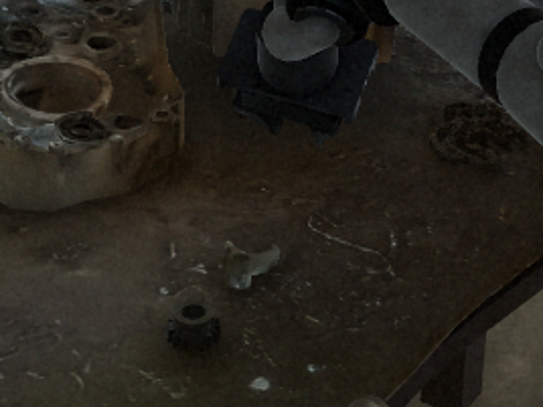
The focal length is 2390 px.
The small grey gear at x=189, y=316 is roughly four centimetres across.
